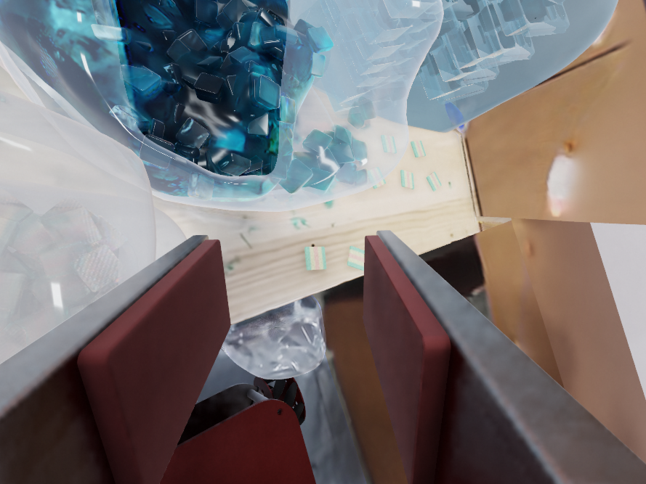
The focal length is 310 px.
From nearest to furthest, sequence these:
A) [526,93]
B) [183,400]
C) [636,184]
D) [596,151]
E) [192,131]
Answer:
[183,400]
[192,131]
[636,184]
[596,151]
[526,93]

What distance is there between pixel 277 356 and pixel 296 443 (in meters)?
0.198

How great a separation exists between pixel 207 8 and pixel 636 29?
46.4 cm

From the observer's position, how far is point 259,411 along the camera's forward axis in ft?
2.051

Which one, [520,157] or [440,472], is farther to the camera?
[520,157]

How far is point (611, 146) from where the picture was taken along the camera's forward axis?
35.5cm

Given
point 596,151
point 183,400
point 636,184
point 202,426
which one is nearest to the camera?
point 183,400

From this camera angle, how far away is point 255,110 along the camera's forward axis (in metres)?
0.212

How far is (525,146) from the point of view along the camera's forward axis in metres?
0.409

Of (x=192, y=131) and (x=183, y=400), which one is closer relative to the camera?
(x=183, y=400)

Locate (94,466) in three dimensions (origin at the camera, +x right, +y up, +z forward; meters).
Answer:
(-0.025, -0.025, 0.035)

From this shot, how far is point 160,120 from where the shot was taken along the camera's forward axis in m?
0.194

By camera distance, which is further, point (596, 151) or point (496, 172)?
point (496, 172)

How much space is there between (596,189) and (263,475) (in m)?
0.727

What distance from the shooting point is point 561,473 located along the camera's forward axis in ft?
0.062

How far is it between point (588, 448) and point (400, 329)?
24 mm

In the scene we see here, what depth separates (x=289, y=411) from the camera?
658 millimetres

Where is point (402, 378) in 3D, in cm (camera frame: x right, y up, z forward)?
(1.1, -1.9, 4.2)

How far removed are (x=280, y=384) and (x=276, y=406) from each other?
0.626ft

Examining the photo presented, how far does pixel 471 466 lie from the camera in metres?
0.029

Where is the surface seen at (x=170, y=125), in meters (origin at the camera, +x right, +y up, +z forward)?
(-0.097, 0.074, 0.199)

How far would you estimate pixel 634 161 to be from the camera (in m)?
0.343

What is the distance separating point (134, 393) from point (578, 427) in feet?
0.144
